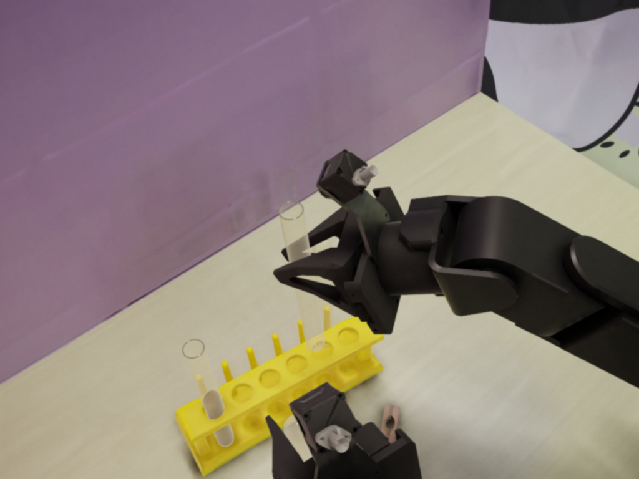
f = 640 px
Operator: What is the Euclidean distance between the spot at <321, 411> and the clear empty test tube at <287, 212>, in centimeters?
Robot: 20.5 cm.
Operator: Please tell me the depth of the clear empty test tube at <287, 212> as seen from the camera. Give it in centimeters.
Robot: 50.0 cm.
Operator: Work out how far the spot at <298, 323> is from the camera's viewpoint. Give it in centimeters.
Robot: 71.8 cm.
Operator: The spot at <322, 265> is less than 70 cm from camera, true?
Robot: Yes.
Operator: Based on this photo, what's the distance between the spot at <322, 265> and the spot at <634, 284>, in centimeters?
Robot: 21.8 cm.
